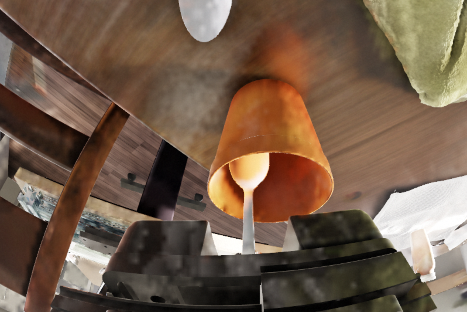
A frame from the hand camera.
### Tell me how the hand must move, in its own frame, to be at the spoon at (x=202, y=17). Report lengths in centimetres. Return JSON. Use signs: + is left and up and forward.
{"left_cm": 2.7, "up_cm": 15.0, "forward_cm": 5.1}

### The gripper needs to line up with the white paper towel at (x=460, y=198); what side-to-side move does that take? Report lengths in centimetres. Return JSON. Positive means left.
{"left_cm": -35.5}

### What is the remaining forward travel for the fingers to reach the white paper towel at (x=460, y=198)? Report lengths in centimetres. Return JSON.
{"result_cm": 10.2}

